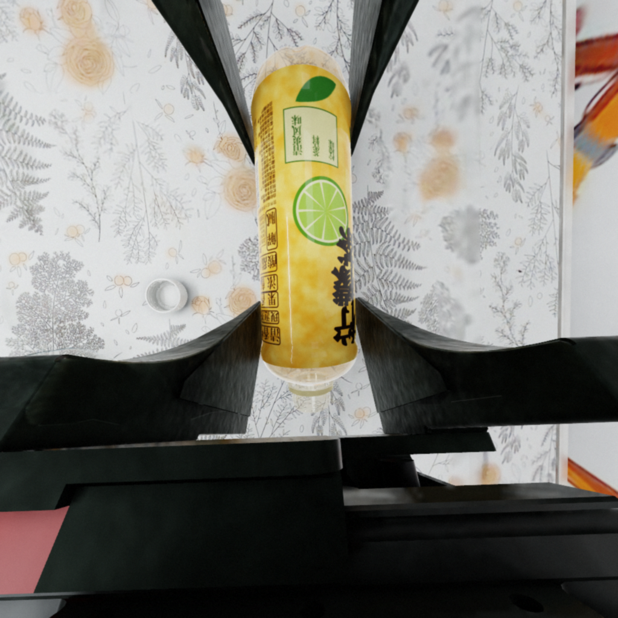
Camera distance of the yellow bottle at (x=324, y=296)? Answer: ~4 inches
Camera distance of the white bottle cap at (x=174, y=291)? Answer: ~8 inches
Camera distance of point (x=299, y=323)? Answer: ~4 inches
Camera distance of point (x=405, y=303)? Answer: ~8 inches
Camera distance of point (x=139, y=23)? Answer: ~7 inches
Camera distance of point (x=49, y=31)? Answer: ~7 inches
